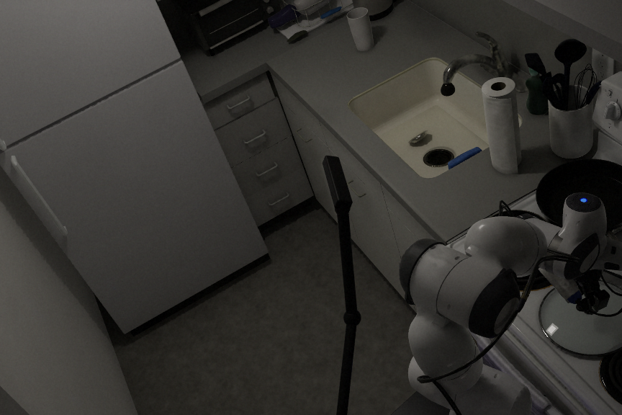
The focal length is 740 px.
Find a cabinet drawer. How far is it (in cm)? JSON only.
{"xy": [261, 172], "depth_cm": 336.0}
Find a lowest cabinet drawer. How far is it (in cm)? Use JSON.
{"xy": [263, 208], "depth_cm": 348.2}
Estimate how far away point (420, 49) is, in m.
2.795
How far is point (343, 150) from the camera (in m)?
2.681
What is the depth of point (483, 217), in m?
2.119
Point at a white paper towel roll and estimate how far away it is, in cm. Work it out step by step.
Position in the image: (502, 137)
Opposite edges: (486, 127), (519, 124)
Size in pixels = √((519 − 486)² + (127 − 124)²) = 33 px
Actual size ≈ 9.1 cm
Distance from the camera = focal length × actual size / size in pixels = 740 × 9.1 / 33 = 204.1 cm
